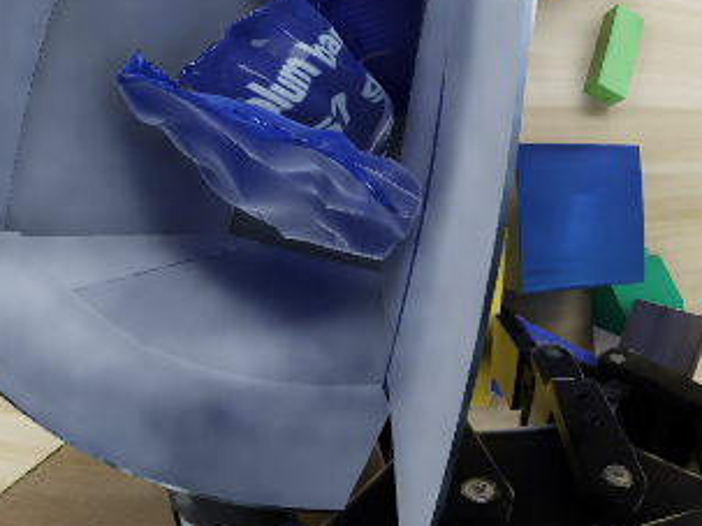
Comparing how far the packet at (x=225, y=149) and the spot at (x=647, y=200) are from the camera, the nearer is the packet at (x=225, y=149).
Measured from the camera, the spot at (x=339, y=198) is 3.2 inches away.
In this image, the depth of the spot at (x=626, y=63) is roughly 6.9 inches.
The straight-line distance between the spot at (x=591, y=114) and the packet at (x=225, y=149) is 6.9 inches.
In the real scene, the spot at (x=167, y=1) and the spot at (x=647, y=200) are separated by 8.5 inches, point to point.
